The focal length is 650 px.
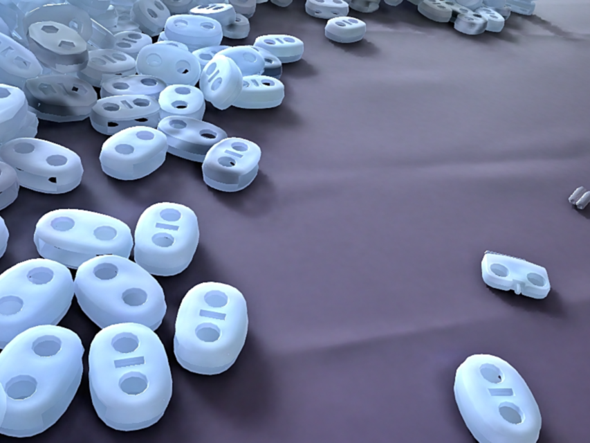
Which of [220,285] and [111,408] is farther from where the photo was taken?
[220,285]

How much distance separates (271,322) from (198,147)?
0.068m

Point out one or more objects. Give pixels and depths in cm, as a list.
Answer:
- white shell [112,387]: 12.0 cm

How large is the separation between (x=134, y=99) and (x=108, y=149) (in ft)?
0.108

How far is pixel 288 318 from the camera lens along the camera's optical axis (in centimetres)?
15.3

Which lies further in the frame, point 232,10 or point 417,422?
point 232,10

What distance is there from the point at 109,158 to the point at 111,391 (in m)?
0.081

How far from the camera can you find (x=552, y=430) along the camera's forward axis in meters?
0.140

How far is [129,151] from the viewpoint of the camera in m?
0.195

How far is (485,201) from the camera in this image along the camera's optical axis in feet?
0.699

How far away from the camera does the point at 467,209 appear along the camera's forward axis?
20.7cm

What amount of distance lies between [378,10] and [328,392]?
0.270 meters

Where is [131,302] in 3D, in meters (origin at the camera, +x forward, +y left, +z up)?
(0.146, 0.036, -0.018)

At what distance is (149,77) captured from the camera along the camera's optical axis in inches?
8.80

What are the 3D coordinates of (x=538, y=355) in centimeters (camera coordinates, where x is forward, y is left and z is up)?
(15.8, -6.0, -3.3)

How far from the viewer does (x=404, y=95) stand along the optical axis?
0.270 metres

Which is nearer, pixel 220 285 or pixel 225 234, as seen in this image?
pixel 220 285

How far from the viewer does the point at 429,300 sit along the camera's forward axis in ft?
0.550
